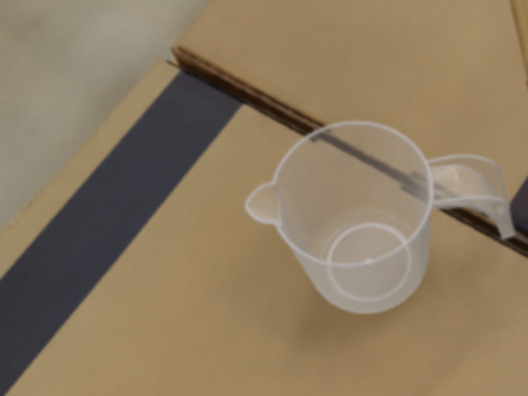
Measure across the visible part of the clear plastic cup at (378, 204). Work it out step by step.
Real size ≈ 9.8 cm
Opposite edges: (295, 254), (461, 155)
Apparent size = √((461 − 295)² + (254 − 155)²) = 193 px
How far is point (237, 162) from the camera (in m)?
0.670
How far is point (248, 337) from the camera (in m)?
0.606
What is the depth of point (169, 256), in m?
0.640
